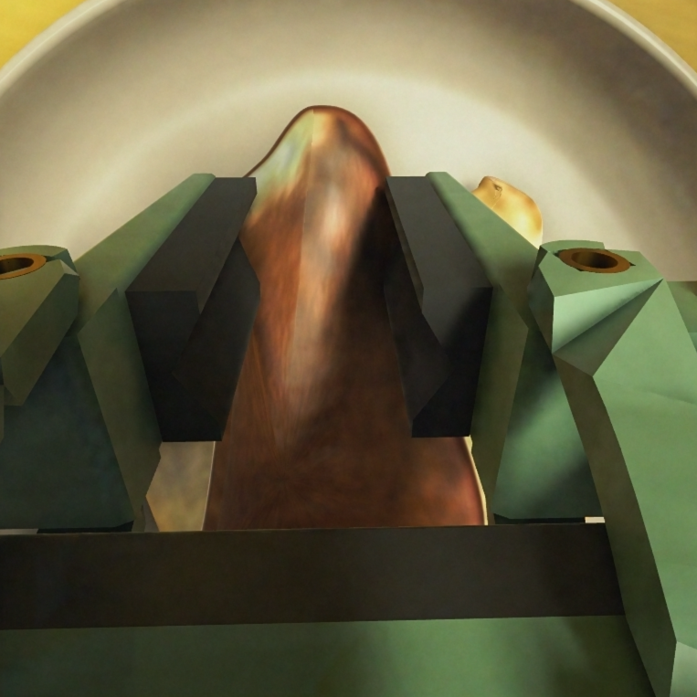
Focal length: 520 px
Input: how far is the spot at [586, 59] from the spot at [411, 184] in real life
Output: Between the spot at [411, 184] and the spot at [586, 59], the distance is 6.0 centimeters.
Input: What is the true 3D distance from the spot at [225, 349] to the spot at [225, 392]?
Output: The distance from the spot at [225, 349] to the spot at [225, 392] is 0.8 centimeters.
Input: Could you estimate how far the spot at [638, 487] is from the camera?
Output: The image puts the spot at [638, 487] at a depth of 2.4 centimeters.
